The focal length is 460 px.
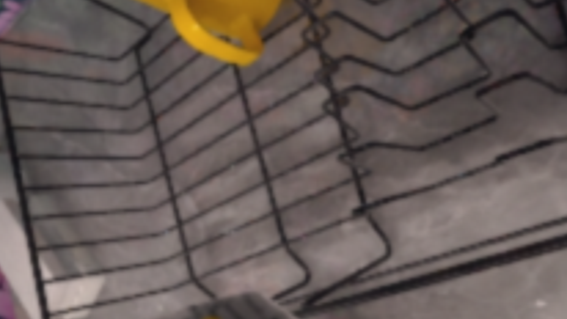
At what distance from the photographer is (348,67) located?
0.357 metres

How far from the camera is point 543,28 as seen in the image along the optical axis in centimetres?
26.9

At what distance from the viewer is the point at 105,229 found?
0.542 meters

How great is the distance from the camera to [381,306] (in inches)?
12.51

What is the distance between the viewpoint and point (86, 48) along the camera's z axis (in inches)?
23.01

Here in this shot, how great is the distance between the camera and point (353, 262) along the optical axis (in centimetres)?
33.6

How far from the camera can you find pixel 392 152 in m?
0.325

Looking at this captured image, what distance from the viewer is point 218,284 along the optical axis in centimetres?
42.5
